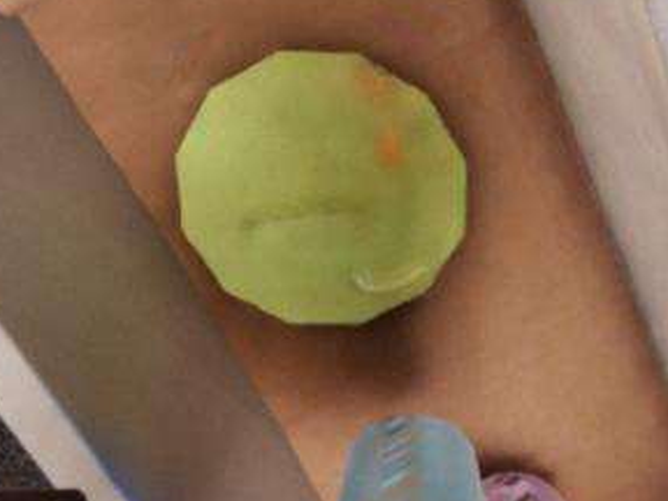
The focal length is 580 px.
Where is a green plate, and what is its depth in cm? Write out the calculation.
Pixel: (349, 179)
Endpoints: (178, 187), (465, 187)
Apparent span = 465 − 178 = 287 px
Actual span ≈ 9.4 cm
Distance = focal length × actual span / apparent span = 580 × 9.4 / 287 = 19.0 cm
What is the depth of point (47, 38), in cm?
18.0
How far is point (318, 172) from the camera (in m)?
0.198
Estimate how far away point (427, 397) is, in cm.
22.5
